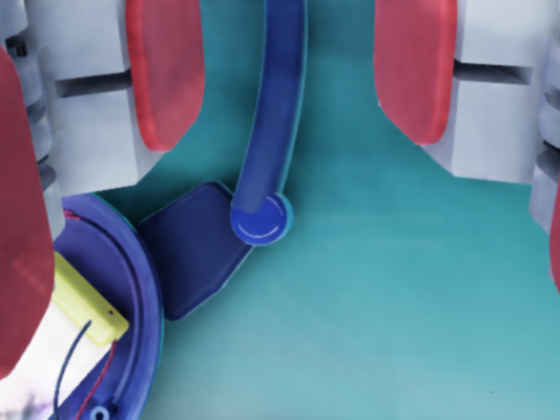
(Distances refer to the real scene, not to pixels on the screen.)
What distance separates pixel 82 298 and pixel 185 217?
0.028 m

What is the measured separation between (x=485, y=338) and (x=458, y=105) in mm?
78

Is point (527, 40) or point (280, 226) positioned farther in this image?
point (280, 226)

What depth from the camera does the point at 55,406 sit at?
152mm

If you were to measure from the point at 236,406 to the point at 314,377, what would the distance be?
20 mm

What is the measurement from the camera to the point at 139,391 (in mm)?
150

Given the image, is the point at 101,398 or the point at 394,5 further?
the point at 101,398

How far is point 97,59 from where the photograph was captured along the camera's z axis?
0.102 meters

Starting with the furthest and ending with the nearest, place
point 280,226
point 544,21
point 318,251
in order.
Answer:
1. point 318,251
2. point 280,226
3. point 544,21

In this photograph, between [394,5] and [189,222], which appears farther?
[189,222]

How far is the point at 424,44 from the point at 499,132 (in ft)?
0.059

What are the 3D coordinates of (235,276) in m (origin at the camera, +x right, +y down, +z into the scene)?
(-0.011, 0.016, 0.171)

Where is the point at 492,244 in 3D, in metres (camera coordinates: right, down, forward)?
(0.050, 0.008, 0.166)

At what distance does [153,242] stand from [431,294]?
6.6cm

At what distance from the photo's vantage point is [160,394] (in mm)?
173

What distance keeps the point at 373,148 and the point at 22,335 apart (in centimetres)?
11.1

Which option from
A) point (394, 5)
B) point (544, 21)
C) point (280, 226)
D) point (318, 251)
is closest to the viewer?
point (544, 21)

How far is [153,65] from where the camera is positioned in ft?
0.358

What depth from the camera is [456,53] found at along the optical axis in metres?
0.105

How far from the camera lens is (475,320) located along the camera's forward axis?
16.6 cm

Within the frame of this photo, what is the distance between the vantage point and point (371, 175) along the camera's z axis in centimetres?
16.8

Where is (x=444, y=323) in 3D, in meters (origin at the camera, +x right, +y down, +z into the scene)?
(0.039, 0.027, 0.167)

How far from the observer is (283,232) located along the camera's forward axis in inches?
5.98
